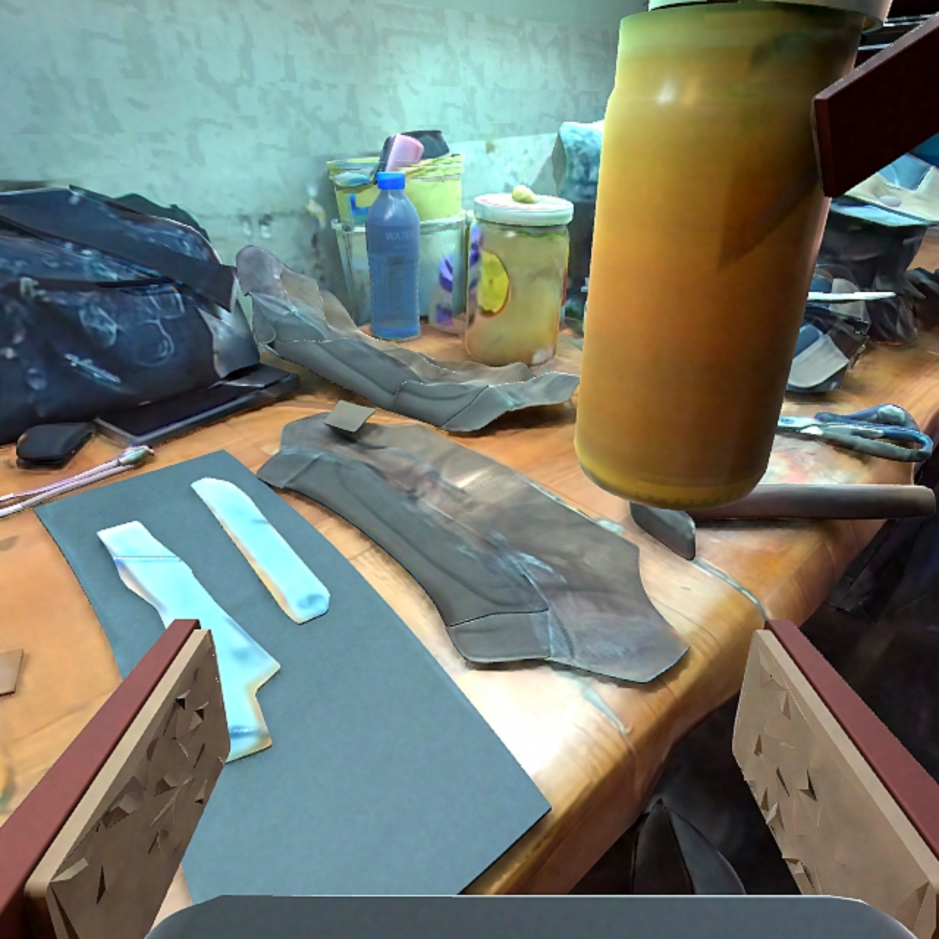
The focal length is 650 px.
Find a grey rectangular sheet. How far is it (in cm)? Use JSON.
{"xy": [426, 815], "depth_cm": 27.0}
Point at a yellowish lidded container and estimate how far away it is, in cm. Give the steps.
Position in the image: (498, 294)
Edges: (466, 289), (561, 297)
Apparent span = sqrt((561 - 466)^2 + (297 - 289)^2) = 95 px
True span: about 10.2 cm
Distance = focal length * true span / apparent span = 650 * 10.2 / 95 = 69.8 cm
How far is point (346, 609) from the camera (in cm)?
37.5
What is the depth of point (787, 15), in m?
0.14
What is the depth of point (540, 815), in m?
0.27
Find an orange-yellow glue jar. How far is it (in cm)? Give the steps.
Position in the image: (672, 181)
Edges: (594, 222), (812, 274)
Apparent span = sqrt((812 - 594)^2 + (274 - 222)^2) = 224 px
True span: about 6.0 cm
Distance = focal length * true span / apparent span = 650 * 6.0 / 224 = 17.4 cm
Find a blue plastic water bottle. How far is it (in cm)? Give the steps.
Position in the image: (395, 294)
Edges: (391, 189), (393, 340)
Apparent span = sqrt((393 - 391)^2 + (340 - 189)^2) = 151 px
True span: about 16.5 cm
Distance = focal length * true span / apparent span = 650 * 16.5 / 151 = 71.0 cm
